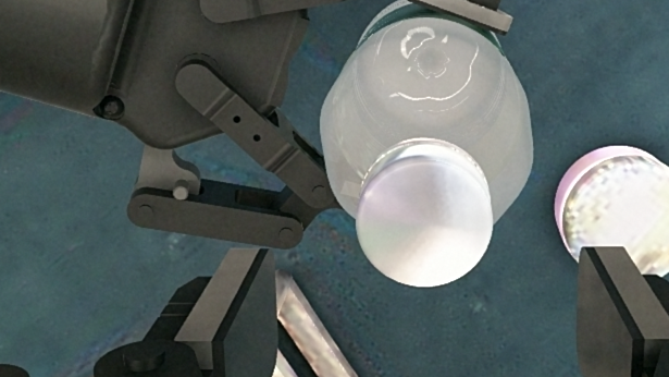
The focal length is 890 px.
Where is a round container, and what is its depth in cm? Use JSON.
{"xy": [586, 161], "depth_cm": 41.6}
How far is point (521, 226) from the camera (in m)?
0.436
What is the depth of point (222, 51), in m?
0.288
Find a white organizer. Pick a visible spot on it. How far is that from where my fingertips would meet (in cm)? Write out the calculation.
Where the fingertips would meet: at (426, 307), depth ≈ 15.1 cm
White organizer: at (298, 312), depth ≈ 43.3 cm
Ahead = object depth - fingertip depth = 43.3 - 15.1 = 28.2 cm
Right of the fingertips ≈ -5.9 cm
Down from the fingertips ≈ 6.0 cm
Total distance = √(ahead² + right² + down²) = √(28.2² + (-5.9)² + 6.0²) = 29.4 cm
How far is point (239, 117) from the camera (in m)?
0.296
